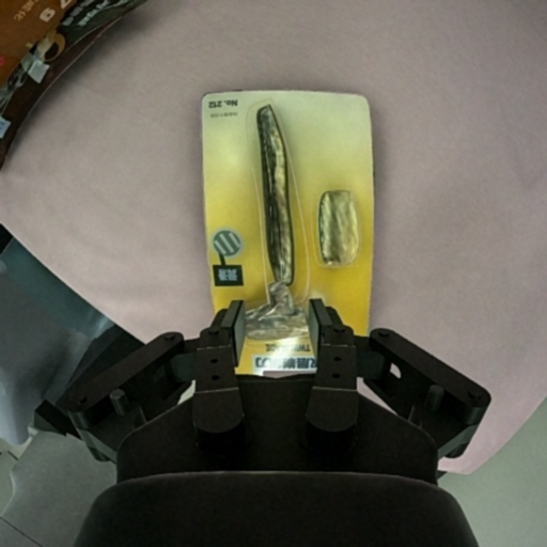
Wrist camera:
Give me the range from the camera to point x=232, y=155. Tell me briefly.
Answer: Depth: 14 cm.
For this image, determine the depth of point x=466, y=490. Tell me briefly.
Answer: Roughly 102 cm from the viewpoint.
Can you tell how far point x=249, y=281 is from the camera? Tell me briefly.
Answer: Roughly 16 cm from the viewpoint.
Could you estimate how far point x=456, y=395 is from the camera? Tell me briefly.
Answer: Close to 6 cm.
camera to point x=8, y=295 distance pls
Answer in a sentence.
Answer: I'd estimate 30 cm.
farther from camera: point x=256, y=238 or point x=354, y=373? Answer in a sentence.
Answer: It's point x=256, y=238.
